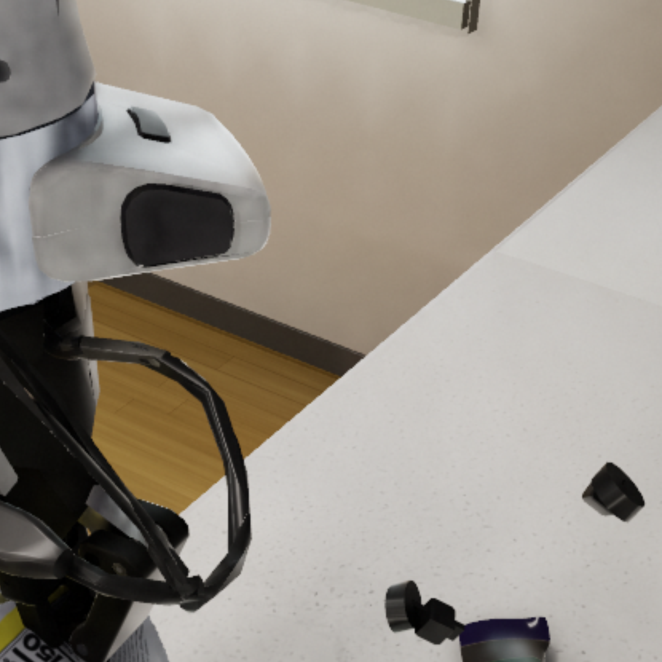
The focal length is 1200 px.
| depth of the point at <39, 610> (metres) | 0.392 |
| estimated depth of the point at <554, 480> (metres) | 0.749 |
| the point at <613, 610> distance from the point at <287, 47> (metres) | 1.620 |
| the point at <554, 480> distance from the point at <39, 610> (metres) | 0.430 |
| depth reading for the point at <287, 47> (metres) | 2.124 |
